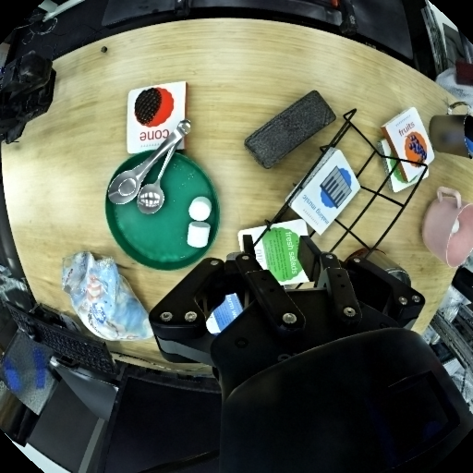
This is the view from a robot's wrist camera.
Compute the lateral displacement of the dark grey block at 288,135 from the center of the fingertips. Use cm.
Should be 3.3 cm right.
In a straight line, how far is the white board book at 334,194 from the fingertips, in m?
0.151 m in a straight line.
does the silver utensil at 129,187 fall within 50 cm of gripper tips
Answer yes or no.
Yes.
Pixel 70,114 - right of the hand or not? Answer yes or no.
No.
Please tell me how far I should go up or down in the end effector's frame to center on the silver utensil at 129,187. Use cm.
The gripper should go 3.1 cm up.
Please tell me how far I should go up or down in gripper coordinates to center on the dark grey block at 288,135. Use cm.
Shift 9.8 cm up.
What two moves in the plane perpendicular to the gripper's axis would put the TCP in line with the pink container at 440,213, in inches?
Go 12.7 in right and 0.6 in up.
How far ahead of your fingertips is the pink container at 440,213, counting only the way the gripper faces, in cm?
8.3 cm more.
